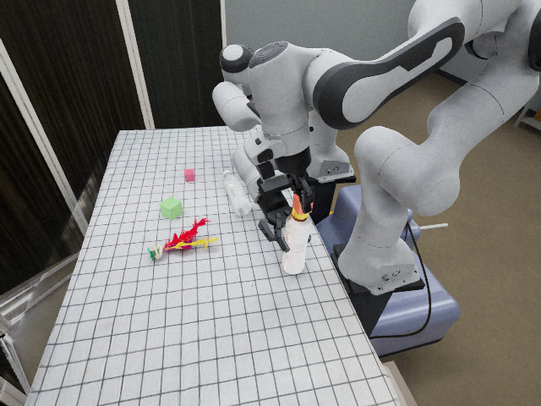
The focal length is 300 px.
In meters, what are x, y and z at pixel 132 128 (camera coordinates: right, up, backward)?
(-0.796, 0.431, -1.730)

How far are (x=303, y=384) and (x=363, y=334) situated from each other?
0.610ft

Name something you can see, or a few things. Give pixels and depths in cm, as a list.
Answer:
- feathered toy (188, 235): 88.4 cm
- white drink bottle (296, 261): 79.8 cm
- clear plastic bottle (236, 192): 101.4 cm
- green cube (172, 208): 95.6 cm

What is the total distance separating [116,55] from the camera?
58.96 inches

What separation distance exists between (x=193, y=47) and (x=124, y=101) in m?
0.494

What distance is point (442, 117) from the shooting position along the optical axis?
58.6 centimetres

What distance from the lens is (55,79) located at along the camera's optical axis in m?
1.274

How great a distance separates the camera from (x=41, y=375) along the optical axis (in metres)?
0.613

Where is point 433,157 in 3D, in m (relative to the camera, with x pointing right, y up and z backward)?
(0.303, 0.084, -0.558)

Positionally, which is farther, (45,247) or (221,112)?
(45,247)

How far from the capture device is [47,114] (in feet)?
4.224

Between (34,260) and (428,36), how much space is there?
1.763 meters

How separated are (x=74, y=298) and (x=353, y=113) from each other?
776 millimetres

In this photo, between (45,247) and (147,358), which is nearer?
(147,358)

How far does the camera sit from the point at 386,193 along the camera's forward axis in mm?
692

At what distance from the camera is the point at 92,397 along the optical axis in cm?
58.7

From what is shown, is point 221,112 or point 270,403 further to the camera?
point 221,112

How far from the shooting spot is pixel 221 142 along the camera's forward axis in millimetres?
1392
